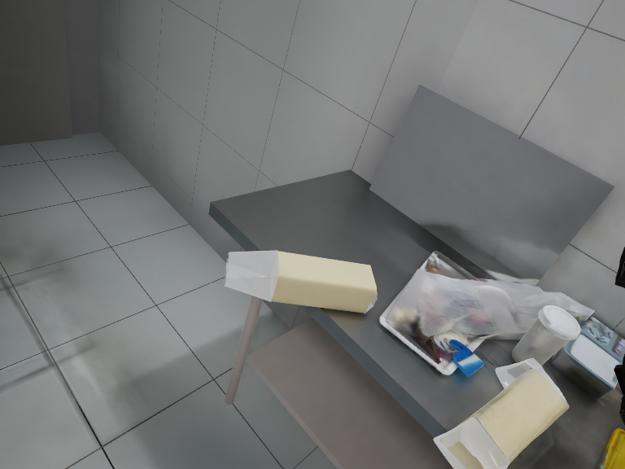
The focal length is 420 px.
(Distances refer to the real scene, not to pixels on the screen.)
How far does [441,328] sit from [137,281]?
1.517m

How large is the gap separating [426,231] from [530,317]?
39.8 centimetres

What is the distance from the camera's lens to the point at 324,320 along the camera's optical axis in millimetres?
921

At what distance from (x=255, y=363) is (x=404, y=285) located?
688 mm

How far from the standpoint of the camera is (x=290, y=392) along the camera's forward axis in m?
1.429

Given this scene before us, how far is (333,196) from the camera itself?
4.319 feet

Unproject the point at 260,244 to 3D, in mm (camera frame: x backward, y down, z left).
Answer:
(-1036, 25, 127)

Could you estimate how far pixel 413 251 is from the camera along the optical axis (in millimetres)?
1195

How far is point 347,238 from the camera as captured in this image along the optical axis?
115.9 cm

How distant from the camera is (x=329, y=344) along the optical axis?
1.642 meters

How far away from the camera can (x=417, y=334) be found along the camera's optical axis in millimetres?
911

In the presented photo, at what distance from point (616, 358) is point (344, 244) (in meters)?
0.689

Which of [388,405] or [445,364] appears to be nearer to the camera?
[445,364]

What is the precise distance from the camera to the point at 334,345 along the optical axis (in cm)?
164.2

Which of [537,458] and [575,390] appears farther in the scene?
[575,390]

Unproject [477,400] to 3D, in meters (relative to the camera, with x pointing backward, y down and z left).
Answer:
(-0.835, 0.329, -0.327)

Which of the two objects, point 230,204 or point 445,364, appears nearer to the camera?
point 445,364
